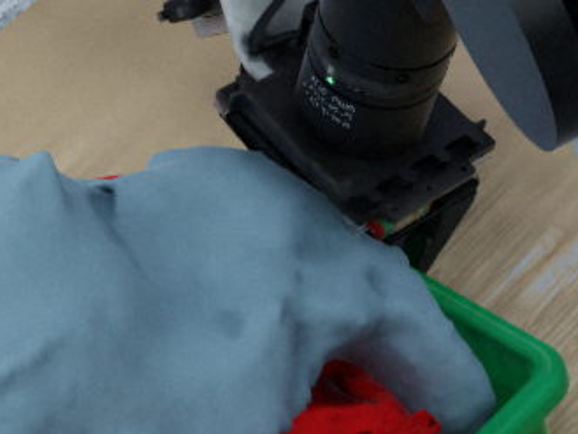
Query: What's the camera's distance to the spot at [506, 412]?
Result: The spot at [506, 412] sits about 28.4 in away.
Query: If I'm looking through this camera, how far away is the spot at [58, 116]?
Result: Approximately 41.2 in.
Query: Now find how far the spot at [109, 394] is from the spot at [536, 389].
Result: roughly 7.4 in
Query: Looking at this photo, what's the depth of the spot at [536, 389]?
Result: 28.5 in or so.
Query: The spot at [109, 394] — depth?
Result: 24.7 in, roughly.
